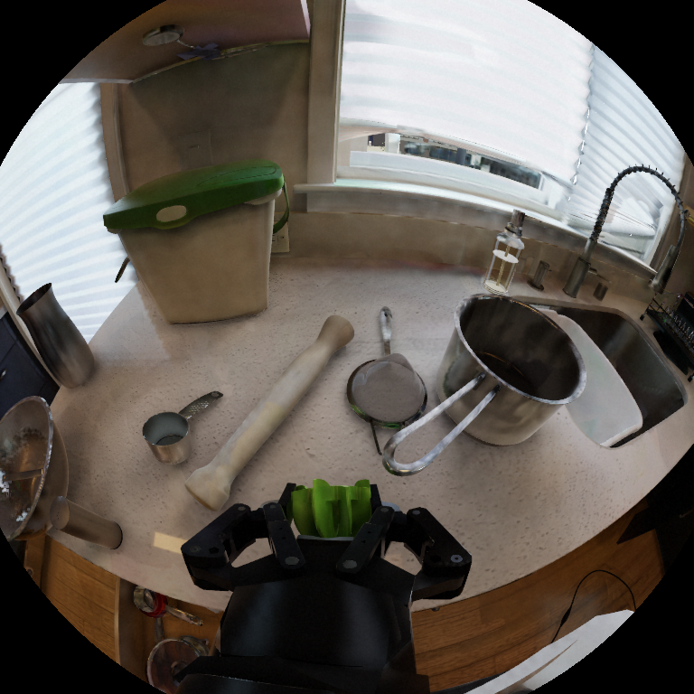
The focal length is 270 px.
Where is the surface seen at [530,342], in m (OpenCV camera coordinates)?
(0.256, -0.006, 0.315)

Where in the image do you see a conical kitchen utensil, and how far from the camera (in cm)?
(384, 397), 27.5 cm

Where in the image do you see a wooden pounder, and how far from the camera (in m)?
(333, 330), 0.342 m

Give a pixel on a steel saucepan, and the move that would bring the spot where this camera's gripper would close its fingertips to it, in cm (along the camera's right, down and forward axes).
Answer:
(520, 346), offset (26.0, -11.5, 14.0)

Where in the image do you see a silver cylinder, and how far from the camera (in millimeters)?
(104, 527), 138 millimeters

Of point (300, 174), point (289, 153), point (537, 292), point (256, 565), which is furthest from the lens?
point (537, 292)

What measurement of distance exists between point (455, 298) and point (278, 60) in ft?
1.955

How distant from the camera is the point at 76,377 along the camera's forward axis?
269 mm

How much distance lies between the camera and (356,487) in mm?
171

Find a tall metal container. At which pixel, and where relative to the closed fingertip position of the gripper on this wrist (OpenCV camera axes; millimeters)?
(51, 327), offset (-409, -142, 26)

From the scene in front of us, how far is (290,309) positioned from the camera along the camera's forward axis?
1.434 feet

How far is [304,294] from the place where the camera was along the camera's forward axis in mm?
472

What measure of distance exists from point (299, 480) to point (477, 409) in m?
0.176

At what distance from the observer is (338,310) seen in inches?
17.35

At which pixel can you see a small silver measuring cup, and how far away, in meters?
(162, 430), 0.244 meters

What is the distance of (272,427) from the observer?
253mm

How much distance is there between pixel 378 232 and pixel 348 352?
12.75 inches

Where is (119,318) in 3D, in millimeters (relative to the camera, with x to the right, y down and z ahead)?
(-459, -58, 407)

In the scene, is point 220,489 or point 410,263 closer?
point 220,489

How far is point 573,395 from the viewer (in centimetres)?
19.4

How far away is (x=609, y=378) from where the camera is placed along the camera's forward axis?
429 millimetres

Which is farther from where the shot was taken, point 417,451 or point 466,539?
point 417,451

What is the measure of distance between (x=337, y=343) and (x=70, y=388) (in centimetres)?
44.8
